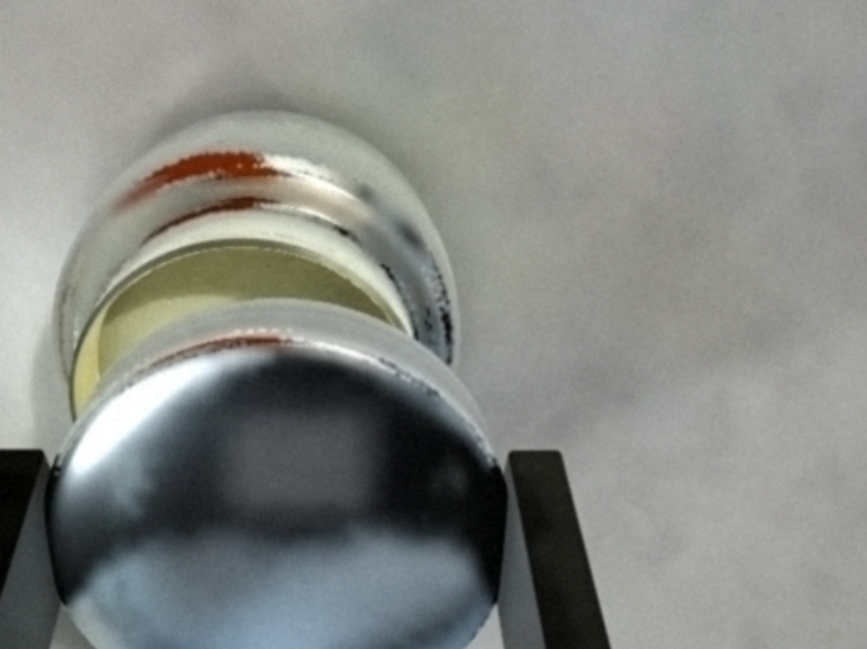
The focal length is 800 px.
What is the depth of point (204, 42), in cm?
16.8
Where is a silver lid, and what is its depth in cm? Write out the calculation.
Position in the image: (229, 487)
Edges: (43, 510), (508, 510)
Apparent size = 508 - 43 = 465 px
Real size ≈ 6.0 cm
Depth = focal length × real size / apparent size = 800 × 6.0 / 465 = 10.3 cm
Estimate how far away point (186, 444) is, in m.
0.100
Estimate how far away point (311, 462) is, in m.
0.101
